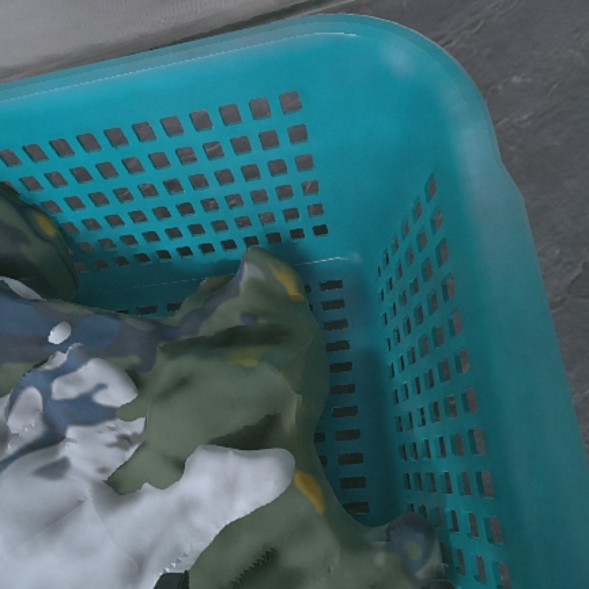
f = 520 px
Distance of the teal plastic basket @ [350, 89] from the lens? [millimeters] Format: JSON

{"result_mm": 169}

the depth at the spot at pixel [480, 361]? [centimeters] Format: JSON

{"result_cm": 13.0}

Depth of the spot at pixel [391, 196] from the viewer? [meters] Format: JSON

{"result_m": 0.191}

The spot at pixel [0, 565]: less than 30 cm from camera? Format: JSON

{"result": true}

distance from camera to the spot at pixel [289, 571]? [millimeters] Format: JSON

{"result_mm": 153}

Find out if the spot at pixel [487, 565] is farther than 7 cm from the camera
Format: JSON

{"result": true}

